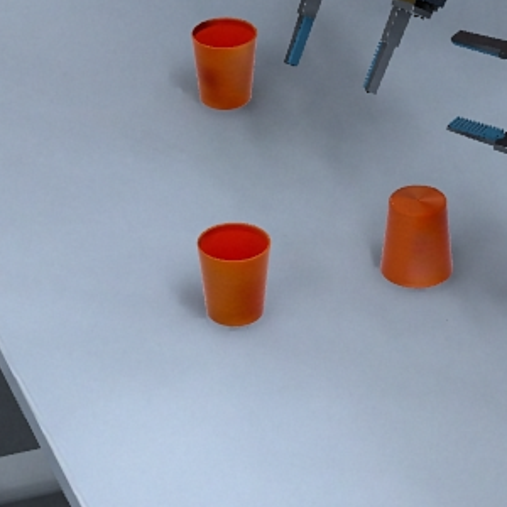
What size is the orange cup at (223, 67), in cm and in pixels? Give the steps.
True size ≈ 9.8 cm
Edges: (223, 17), (223, 109)
Size in pixels = 109 - 17 = 92 px
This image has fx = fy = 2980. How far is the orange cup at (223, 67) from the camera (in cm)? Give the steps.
Distance = focal length × true size / size in pixels = 2980 × 9.8 / 92 = 317.4 cm
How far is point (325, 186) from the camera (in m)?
2.981
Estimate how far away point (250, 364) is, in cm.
273.0
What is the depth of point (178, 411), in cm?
267.6
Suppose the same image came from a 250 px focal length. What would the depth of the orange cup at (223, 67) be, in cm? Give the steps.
Distance = focal length × true size / size in pixels = 250 × 9.8 / 92 = 26.6 cm
